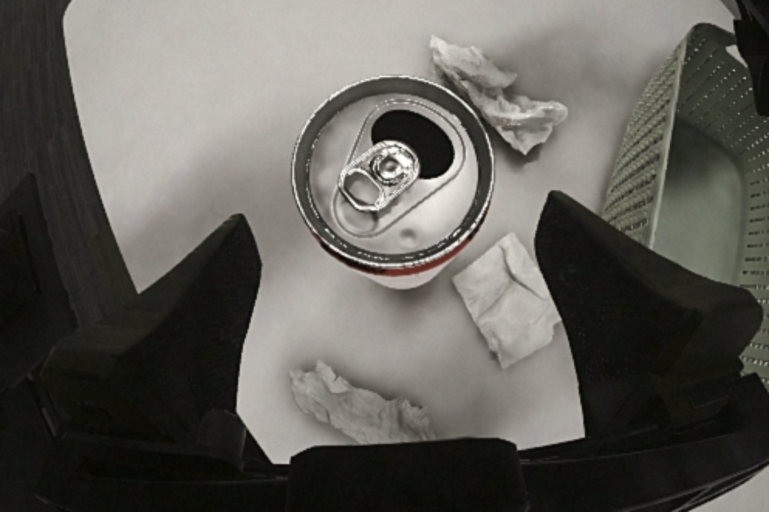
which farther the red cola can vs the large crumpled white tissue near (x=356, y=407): large crumpled white tissue
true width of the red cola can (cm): 5.5
